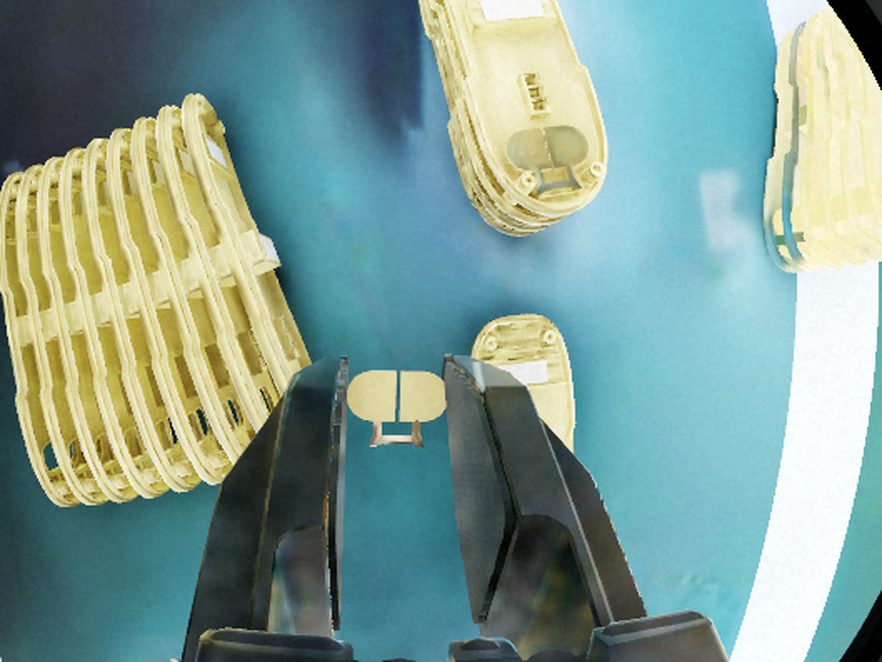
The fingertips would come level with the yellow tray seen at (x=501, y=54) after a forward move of 5 centimetres.
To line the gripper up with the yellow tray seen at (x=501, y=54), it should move 3 centimetres to the right and 6 centimetres up.
